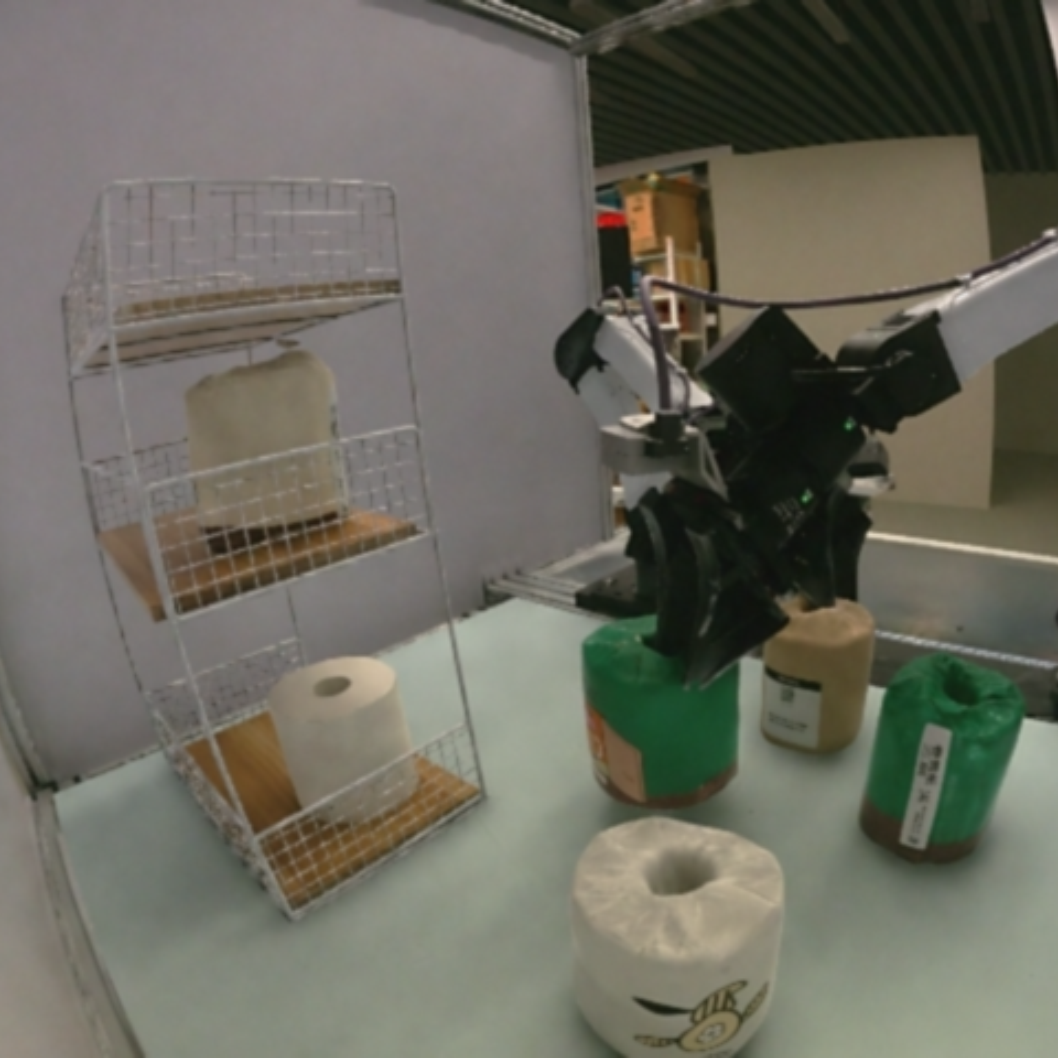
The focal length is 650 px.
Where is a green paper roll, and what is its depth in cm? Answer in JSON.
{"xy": [655, 719], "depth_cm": 41.9}
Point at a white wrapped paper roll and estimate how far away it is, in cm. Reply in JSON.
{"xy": [706, 990], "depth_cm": 23.8}
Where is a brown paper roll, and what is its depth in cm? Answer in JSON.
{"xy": [812, 662], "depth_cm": 52.4}
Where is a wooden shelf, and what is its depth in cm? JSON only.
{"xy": [188, 298], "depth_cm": 29.7}
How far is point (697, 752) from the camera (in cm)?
43.4
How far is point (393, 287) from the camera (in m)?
0.401
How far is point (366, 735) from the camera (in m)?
0.467
